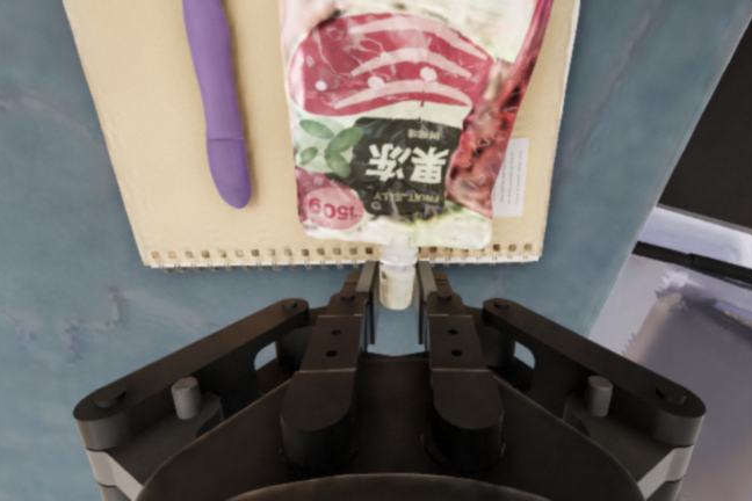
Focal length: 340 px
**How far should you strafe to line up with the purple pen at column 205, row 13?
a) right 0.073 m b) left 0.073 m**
b)

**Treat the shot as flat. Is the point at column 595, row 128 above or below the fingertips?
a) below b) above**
b)

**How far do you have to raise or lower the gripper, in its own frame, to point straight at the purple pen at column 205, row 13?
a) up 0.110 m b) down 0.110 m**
a)

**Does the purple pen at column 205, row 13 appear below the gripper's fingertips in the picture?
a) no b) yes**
a)

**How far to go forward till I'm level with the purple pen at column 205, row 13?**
0.012 m

